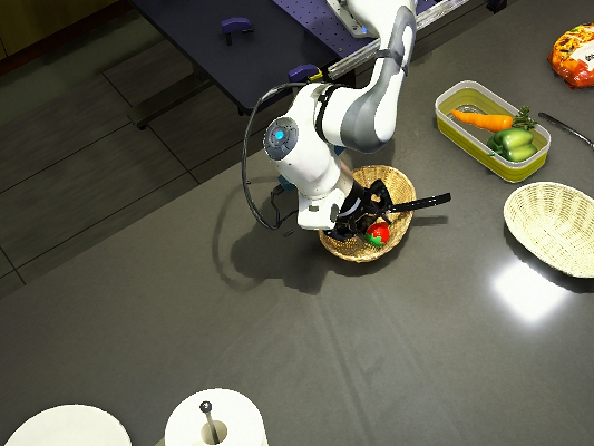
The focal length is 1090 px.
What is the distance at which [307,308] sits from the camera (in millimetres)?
1965

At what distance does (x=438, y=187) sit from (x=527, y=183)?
16.9cm

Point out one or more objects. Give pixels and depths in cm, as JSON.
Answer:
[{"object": "orange carrot", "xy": [483, 122], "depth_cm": 215.4}, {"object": "red strawberry", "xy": [379, 233], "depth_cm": 200.2}, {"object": "black spoon", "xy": [397, 207], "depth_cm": 201.9}]

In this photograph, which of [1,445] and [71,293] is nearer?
[1,445]

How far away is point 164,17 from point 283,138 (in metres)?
1.000

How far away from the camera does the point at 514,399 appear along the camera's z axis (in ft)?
5.955

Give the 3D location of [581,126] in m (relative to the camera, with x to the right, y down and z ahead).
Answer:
(0.563, -0.191, 2.175)

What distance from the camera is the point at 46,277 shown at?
2.061 meters

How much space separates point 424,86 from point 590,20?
40.3 centimetres

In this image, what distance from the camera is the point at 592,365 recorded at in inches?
72.53

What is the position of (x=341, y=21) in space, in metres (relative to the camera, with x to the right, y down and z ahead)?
(0.103, -0.466, 2.534)

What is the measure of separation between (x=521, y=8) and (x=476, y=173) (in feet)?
1.605

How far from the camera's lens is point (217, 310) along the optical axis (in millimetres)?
1979

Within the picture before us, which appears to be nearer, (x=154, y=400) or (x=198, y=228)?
(x=154, y=400)

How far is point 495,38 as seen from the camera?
235.3cm

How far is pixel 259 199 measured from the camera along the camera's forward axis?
213.4 cm

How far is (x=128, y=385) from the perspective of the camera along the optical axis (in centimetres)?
189.8

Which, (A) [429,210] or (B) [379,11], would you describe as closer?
(B) [379,11]
